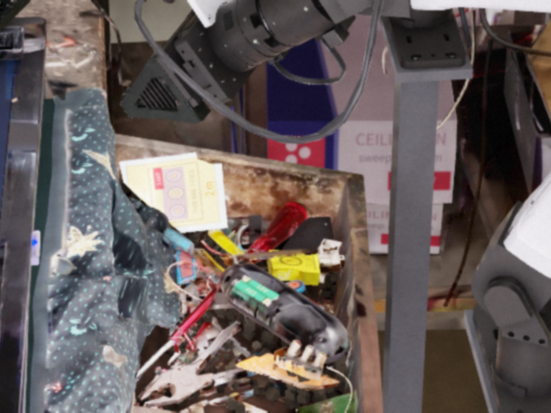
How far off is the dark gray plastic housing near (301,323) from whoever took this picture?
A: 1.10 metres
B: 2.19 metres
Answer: B
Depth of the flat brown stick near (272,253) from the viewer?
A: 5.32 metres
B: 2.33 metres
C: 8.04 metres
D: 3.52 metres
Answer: B
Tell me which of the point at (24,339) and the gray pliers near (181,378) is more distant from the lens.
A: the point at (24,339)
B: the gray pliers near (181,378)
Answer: B
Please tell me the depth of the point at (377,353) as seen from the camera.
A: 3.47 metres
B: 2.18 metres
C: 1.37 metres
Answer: B
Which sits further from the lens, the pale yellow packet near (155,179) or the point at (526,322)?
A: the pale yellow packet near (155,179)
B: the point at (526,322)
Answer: A
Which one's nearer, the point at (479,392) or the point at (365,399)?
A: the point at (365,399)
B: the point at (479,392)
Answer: A
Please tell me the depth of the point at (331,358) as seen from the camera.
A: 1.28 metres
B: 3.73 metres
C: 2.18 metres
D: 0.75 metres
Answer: C
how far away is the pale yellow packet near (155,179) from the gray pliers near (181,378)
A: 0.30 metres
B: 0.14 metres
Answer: A
